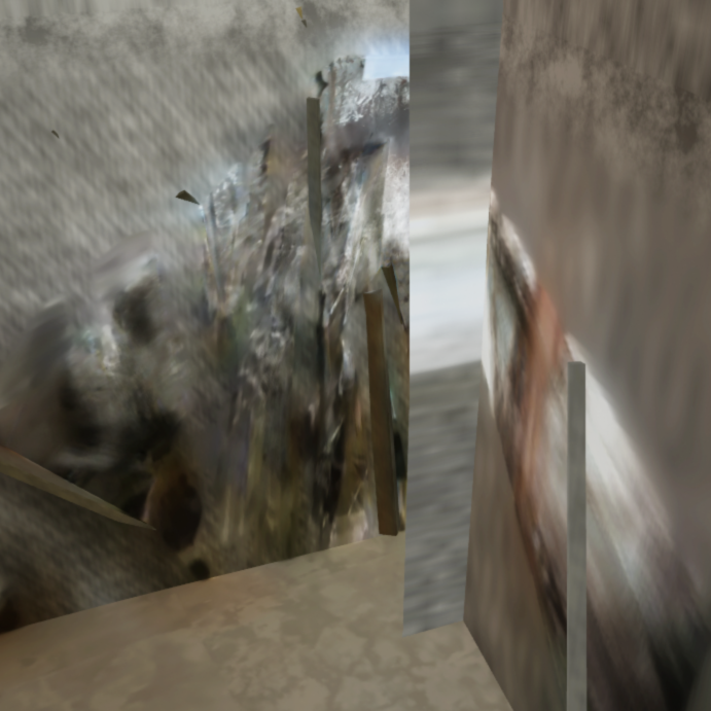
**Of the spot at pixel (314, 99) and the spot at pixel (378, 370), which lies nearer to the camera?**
the spot at pixel (314, 99)

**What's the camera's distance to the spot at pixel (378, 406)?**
2.41 m

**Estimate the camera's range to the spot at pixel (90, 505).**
2.21 m

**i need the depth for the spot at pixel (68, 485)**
2.17 m

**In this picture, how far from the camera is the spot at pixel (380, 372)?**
2.35 m

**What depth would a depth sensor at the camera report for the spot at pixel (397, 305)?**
2.30 m

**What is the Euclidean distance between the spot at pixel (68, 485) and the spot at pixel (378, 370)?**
0.77 m

